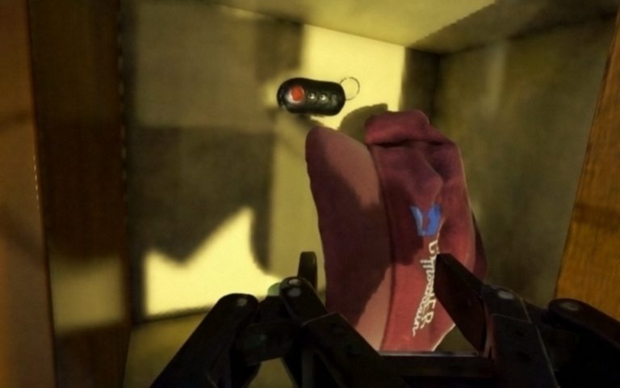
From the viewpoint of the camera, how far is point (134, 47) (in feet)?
0.795

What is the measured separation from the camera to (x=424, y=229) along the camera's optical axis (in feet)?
0.665

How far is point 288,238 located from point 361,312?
0.190 metres

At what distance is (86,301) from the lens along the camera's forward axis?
118mm

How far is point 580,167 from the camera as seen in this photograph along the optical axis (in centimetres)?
24.4

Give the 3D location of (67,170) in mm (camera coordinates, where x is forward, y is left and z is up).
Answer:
(96, 73, 7)

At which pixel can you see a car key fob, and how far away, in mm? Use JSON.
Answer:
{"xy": [331, 96], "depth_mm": 296}

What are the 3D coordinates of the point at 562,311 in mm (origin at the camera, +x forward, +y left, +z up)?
(103, -82, -38)

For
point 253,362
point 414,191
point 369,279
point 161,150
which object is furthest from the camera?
point 161,150

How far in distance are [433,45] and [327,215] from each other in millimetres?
287

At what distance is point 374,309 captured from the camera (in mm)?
161

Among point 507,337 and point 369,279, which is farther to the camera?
point 369,279

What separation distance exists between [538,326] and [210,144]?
25.4cm

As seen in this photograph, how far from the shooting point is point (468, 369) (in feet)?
0.257

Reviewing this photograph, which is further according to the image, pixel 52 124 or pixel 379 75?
pixel 379 75

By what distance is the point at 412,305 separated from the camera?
191mm

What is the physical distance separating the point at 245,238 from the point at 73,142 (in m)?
0.216

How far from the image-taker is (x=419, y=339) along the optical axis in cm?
20.7
